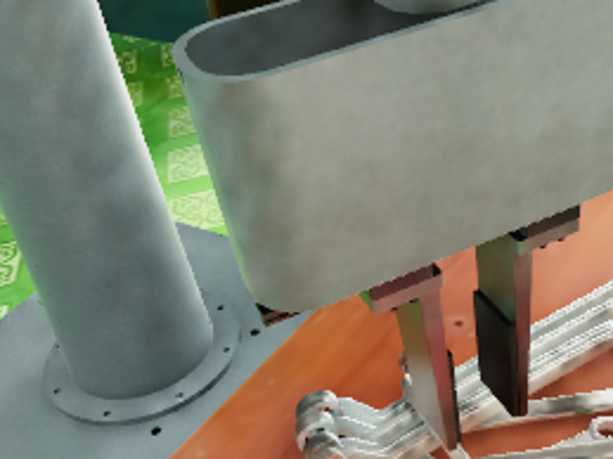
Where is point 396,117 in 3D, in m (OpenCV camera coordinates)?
(0.026, -0.033, 0.257)

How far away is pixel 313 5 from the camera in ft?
0.892

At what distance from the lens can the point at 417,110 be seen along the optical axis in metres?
0.258

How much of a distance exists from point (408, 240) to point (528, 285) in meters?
0.069

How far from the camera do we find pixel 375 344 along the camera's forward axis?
1.676 ft

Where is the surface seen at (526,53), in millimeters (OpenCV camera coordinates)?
(67, -53, 263)

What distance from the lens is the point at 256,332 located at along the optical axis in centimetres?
117.6

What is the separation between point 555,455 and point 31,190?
0.678m

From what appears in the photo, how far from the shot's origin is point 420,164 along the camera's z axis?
26.9cm

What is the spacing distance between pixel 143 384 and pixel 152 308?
105 millimetres

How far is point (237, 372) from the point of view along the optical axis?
112.0 cm

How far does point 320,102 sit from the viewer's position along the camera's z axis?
24.5cm

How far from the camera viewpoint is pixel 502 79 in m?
0.264

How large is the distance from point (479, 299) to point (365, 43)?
14.5 centimetres

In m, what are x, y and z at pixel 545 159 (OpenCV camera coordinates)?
(0.079, -0.023, 0.287)

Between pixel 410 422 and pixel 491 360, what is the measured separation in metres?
0.086

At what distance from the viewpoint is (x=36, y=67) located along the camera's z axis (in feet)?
2.865

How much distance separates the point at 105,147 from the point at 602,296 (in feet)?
1.971
